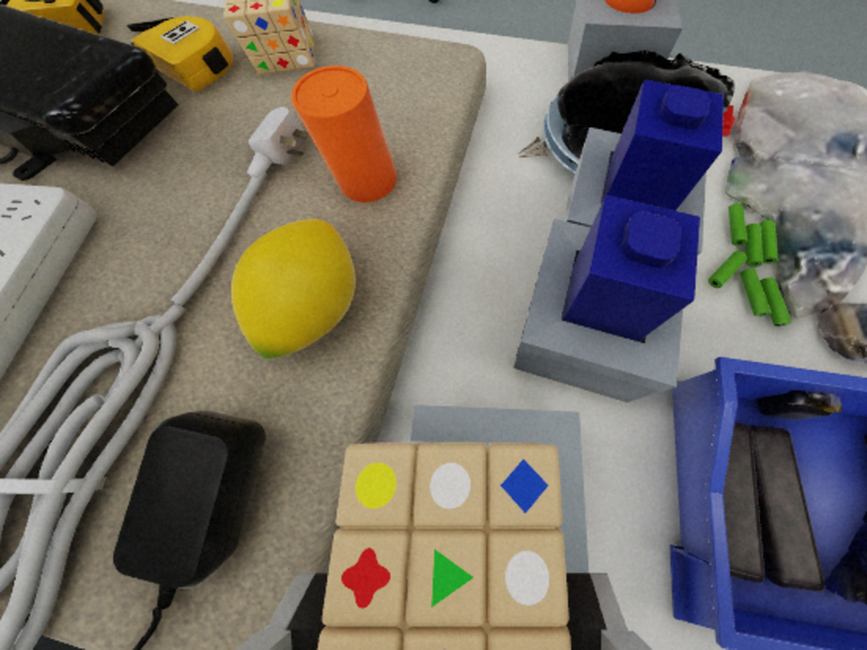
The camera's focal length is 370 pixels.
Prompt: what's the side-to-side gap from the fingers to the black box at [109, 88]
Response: Laterally, the black box at [109, 88] lies away from the gripper tips by 0.277 m left.

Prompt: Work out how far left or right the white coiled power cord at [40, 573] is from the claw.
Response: The lateral move that lines the hand up with the white coiled power cord at [40, 573] is 0.221 m left.

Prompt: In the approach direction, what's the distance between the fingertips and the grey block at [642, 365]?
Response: Along the tool axis, the grey block at [642, 365] sits beyond the tool tip by 0.112 m.

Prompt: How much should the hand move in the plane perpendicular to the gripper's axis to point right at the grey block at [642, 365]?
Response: For a straight-on approach to the grey block at [642, 365], shift the end effector 0.099 m right and 0.027 m up.

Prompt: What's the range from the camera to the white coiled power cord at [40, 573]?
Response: The estimated depth of the white coiled power cord at [40, 573] from the camera is 0.191 m.

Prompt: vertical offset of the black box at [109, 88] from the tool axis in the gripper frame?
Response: The up/down offset of the black box at [109, 88] from the tool axis, in the gripper frame, is 0.213 m up.

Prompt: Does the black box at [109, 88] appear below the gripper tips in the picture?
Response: No.

